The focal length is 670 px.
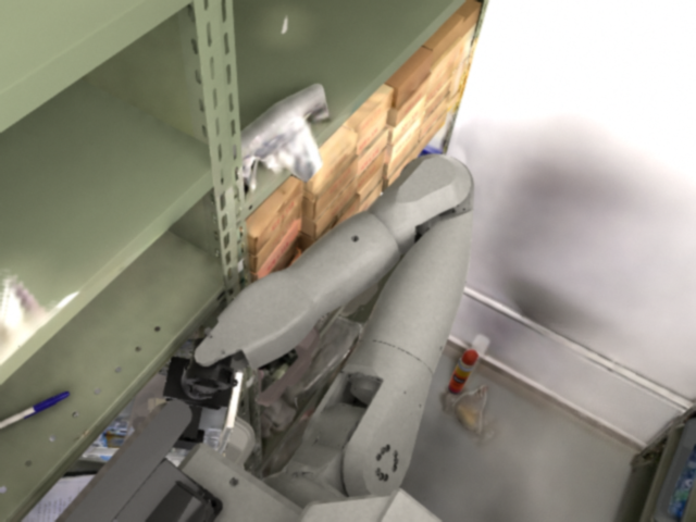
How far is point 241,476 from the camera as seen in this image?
0.73 metres

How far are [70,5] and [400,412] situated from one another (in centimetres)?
58.7

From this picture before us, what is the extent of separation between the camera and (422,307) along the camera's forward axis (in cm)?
91.1

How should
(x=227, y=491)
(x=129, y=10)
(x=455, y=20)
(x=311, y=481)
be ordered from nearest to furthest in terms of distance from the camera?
(x=129, y=10)
(x=227, y=491)
(x=311, y=481)
(x=455, y=20)

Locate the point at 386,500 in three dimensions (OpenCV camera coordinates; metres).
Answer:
(0.037, 0.229, 0.640)

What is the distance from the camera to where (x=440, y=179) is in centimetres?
100.5

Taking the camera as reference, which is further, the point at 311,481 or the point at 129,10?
the point at 311,481

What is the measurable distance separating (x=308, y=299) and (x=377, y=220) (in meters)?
0.16

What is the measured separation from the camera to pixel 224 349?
911 millimetres

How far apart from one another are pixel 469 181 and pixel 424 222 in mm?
94

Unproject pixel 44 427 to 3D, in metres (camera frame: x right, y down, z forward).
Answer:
(-0.397, 0.218, 0.873)

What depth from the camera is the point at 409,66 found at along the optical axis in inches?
52.14

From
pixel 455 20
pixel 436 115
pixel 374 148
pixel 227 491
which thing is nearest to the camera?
pixel 227 491

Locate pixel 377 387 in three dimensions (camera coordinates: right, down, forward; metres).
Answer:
(0.038, 0.163, 0.859)

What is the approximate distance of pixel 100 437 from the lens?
1.12m

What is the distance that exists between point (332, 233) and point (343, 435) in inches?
12.07

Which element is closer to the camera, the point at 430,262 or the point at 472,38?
the point at 430,262

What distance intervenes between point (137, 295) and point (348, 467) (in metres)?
0.42

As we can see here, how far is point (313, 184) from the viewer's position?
112.7 cm

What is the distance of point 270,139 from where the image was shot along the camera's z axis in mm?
1015

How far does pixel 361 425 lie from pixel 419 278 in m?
0.22

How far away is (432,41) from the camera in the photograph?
4.526 ft

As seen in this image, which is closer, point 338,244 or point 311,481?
point 311,481
